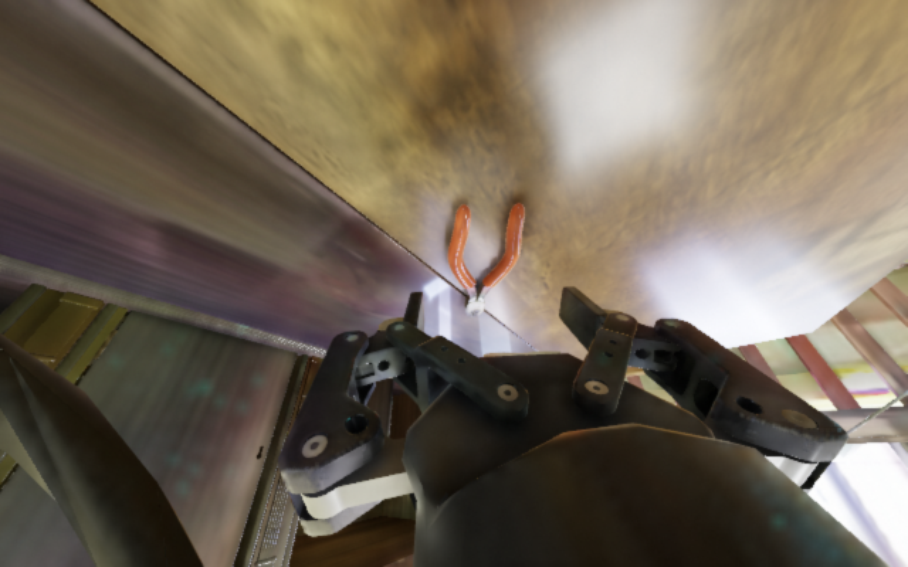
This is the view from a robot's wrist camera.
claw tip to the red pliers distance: 39 mm.
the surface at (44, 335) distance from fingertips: 318 mm.
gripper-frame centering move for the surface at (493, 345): Right 34 mm, down 131 mm.
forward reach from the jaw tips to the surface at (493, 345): 129 mm.
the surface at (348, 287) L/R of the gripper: Left.
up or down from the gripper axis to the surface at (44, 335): Down.
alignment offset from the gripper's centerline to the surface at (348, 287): Left 109 mm, down 11 mm.
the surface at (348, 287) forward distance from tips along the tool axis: 48 mm.
